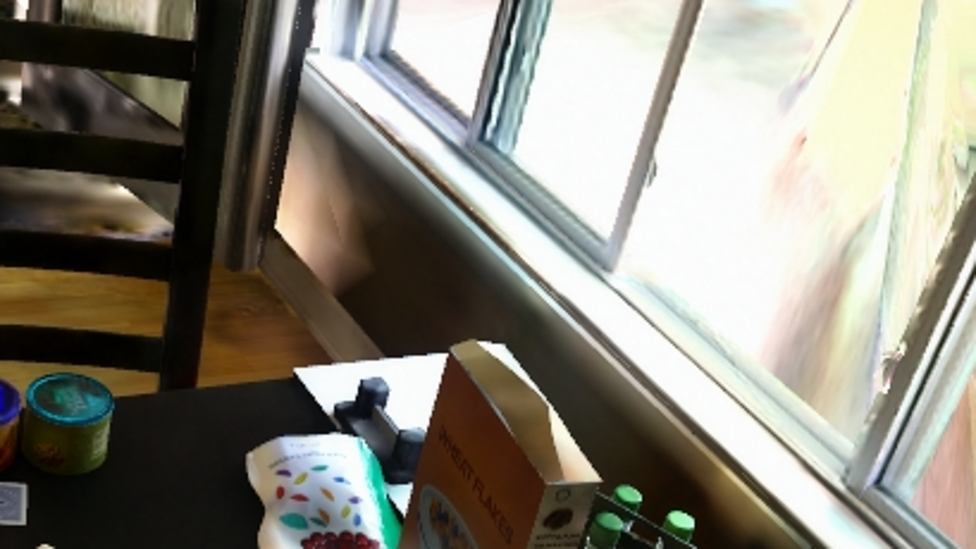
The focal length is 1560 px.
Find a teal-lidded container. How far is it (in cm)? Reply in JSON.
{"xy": [53, 406], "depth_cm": 150.8}
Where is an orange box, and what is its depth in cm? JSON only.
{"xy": [473, 543], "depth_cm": 127.6}
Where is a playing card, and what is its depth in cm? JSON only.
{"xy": [5, 502], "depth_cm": 147.5}
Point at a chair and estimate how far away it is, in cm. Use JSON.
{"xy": [84, 347], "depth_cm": 203.4}
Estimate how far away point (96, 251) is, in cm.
198.1
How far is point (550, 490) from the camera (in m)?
1.165
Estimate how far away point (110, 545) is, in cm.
145.5
